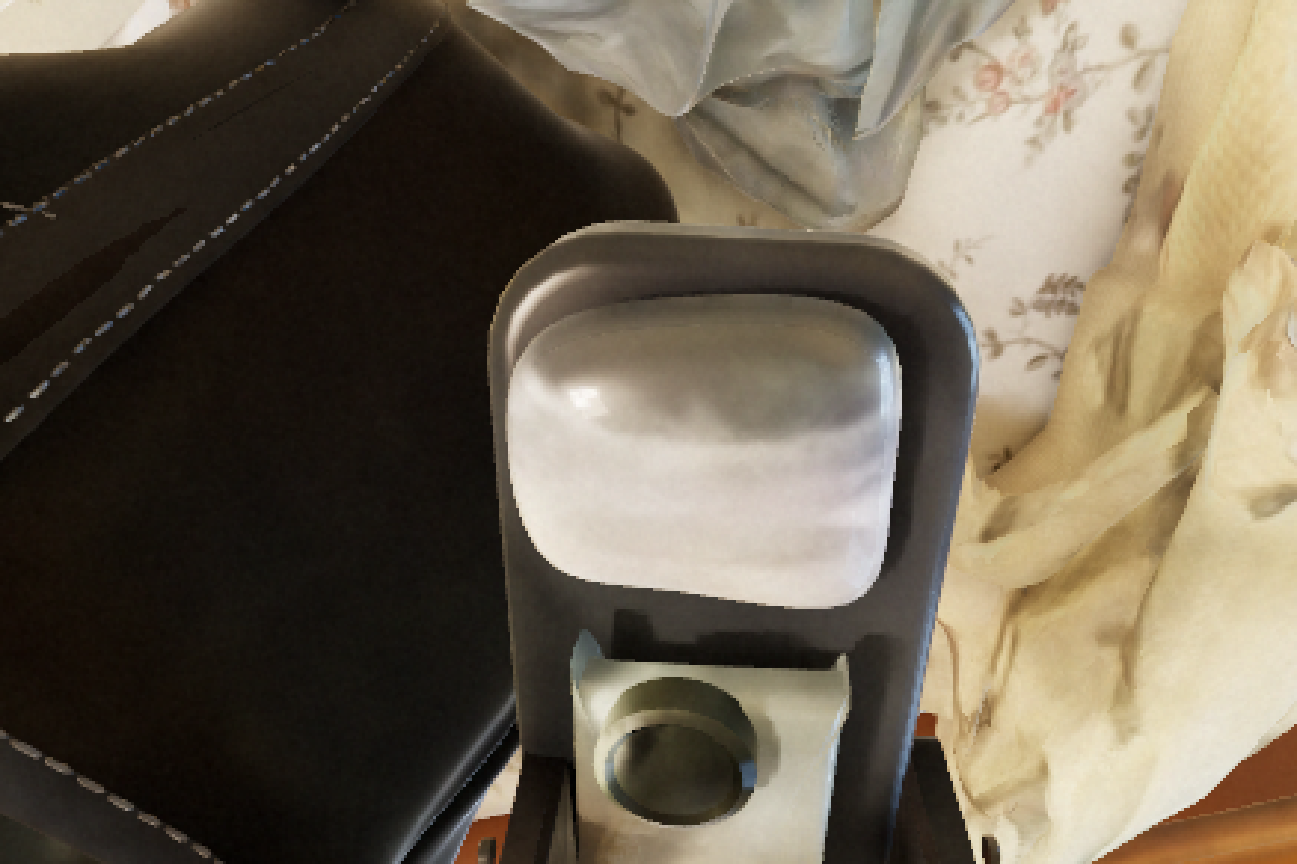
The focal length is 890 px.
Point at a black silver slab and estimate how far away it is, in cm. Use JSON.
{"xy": [710, 443], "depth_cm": 9.1}
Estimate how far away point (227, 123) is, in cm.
20.0
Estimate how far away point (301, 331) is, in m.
0.182
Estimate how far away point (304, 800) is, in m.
0.160
